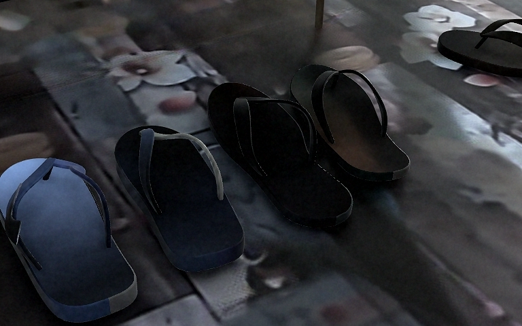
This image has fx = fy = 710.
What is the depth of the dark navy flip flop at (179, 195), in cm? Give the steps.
Real size: about 8.4 cm
Edge pixels: (146, 216), (220, 172)
Size in pixels = sqrt((220 - 146)^2 + (216 - 172)^2) = 86 px
Distance = focal length * real size / size in pixels = 710 * 8.4 / 86 = 69.3 cm
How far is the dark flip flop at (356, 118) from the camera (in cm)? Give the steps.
Real size: about 8.9 cm
Edge pixels: (319, 143), (383, 101)
Size in pixels = sqrt((383 - 319)^2 + (143 - 101)^2) = 77 px
Distance = focal length * real size / size in pixels = 710 * 8.9 / 77 = 82.1 cm
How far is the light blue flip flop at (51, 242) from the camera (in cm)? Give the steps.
Real size: about 8.6 cm
Edge pixels: (18, 256), (110, 220)
Size in pixels = sqrt((110 - 18)^2 + (256 - 220)^2) = 99 px
Distance = focal length * real size / size in pixels = 710 * 8.6 / 99 = 61.7 cm
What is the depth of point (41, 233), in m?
0.652
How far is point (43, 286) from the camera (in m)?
0.601
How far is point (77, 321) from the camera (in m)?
0.585
